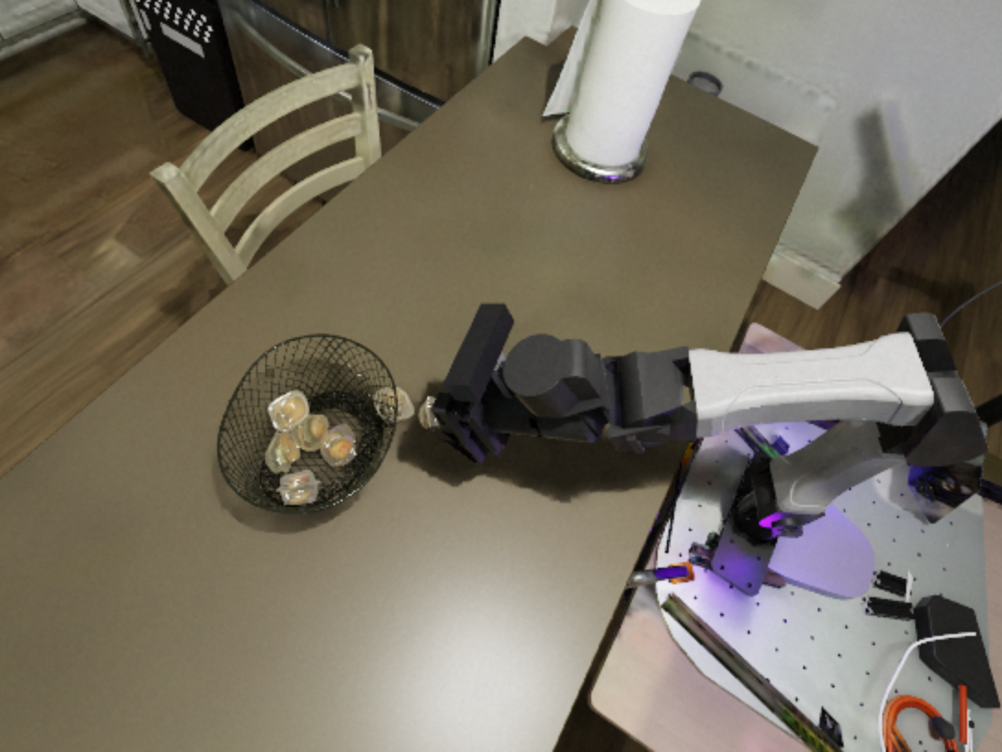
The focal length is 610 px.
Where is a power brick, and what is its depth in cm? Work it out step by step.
Pixel: (969, 653)
Endpoints: (923, 663), (983, 646)
Apparent size = sqrt((983 - 923)^2 + (663 - 646)^2) = 62 px
Real size: about 8.4 cm
Depth = focal length * real size / apparent size = 610 * 8.4 / 62 = 82.6 cm
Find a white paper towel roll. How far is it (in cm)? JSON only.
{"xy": [629, 23], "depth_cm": 85.3}
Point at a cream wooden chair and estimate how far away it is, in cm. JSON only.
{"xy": [177, 194], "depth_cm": 88.3}
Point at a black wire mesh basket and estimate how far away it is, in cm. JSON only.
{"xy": [271, 498], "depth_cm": 68.6}
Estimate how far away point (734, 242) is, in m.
1.049
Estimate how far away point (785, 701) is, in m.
0.746
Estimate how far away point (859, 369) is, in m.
0.492
